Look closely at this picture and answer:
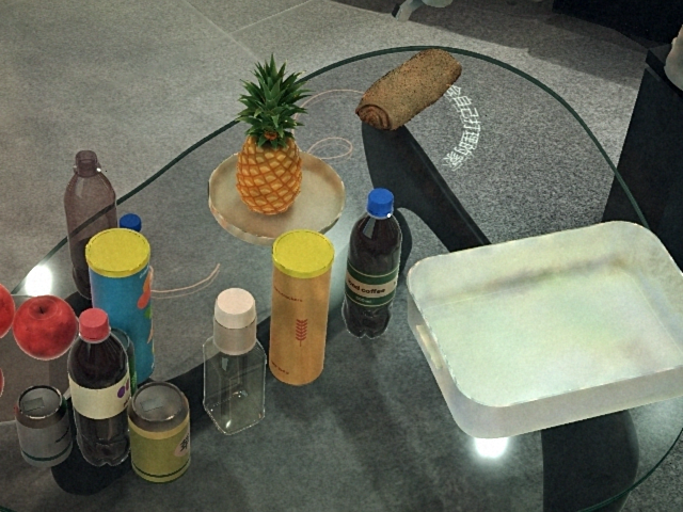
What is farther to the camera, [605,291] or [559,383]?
[605,291]

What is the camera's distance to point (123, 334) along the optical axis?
4.744 feet

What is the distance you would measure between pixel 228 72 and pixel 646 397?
1357 mm

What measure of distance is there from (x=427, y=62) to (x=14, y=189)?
2.757ft

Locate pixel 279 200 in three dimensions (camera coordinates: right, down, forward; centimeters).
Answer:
(-8.5, -7.6, 173.1)

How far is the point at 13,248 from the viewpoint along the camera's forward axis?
7.355ft

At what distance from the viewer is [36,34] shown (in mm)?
2687

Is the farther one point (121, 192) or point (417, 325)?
point (121, 192)

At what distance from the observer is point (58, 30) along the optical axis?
270.2 centimetres

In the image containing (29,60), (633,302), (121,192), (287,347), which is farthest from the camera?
(29,60)

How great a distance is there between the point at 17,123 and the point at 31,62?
19.6cm

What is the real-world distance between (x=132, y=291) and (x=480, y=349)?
0.459 meters

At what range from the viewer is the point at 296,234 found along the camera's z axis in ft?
4.801

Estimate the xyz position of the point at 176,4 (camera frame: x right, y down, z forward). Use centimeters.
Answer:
(-36.1, -55.1, 279.5)

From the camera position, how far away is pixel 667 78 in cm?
205.9

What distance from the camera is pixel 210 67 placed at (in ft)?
8.671

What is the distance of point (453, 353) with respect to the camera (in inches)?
63.45

